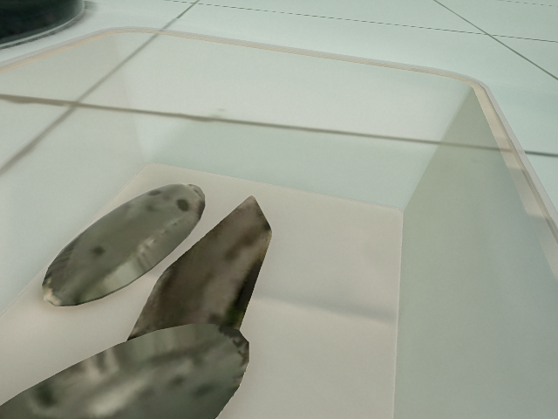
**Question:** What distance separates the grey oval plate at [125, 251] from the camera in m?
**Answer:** about 0.128 meters

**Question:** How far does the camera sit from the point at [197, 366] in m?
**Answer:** about 0.100 meters

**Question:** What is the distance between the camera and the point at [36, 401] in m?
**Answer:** about 0.086 meters

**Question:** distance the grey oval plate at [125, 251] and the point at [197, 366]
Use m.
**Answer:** about 0.044 meters

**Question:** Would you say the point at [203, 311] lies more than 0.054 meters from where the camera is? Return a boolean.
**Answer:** true

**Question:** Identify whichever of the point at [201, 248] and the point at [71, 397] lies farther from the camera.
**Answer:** the point at [201, 248]

